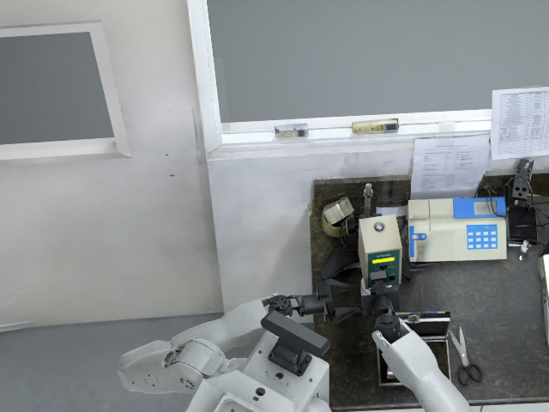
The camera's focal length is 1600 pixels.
### What's the depth of the scissors seen at column 457, row 345 in this frame?
15.2 feet

### Find the real distance, not the image one, between the white remote control seen at column 280, row 130 and the spot at column 491, row 180.
2.2 feet

### How far does the camera sit from the black electrode holder stand seen at column 515, row 215?
15.6 feet

### Quick one: depth of the yellow remote control seen at column 355, row 128?
14.9 feet

### Work out how far the white remote control seen at column 280, row 130 is from the camera's viewpoint.
14.9 feet

### Can you tell how far the spot at column 491, row 180 is from the camera?
15.5 feet

### Looking at this photo, what's the depth of the spot at column 276, row 134?
14.9 feet

### If I'm looking through this camera, how far away is the spot at column 449, row 150?
15.1 feet

